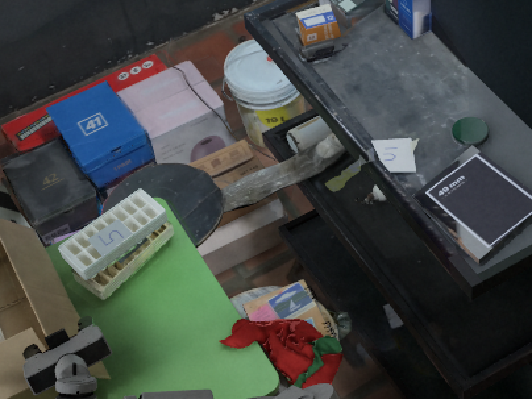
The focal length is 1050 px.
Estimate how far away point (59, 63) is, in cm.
384.3
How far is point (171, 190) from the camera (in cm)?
273.5
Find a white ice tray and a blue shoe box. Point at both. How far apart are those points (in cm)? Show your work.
White ice tray: pixel (131, 208), depth ≈ 251.4 cm
Blue shoe box: pixel (87, 119), depth ≈ 332.1 cm
Difference across the image ≈ 38.9 cm
Depth difference = 332.1 - 251.4 = 80.7 cm
Total distance = sqrt(difference across the image^2 + depth difference^2) = sqrt(38.9^2 + 80.7^2) = 89.6 cm
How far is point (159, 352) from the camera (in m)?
2.370
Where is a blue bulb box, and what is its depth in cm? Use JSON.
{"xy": [416, 9], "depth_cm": 242.2}
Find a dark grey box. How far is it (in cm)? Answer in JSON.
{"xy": [494, 200], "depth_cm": 213.1}
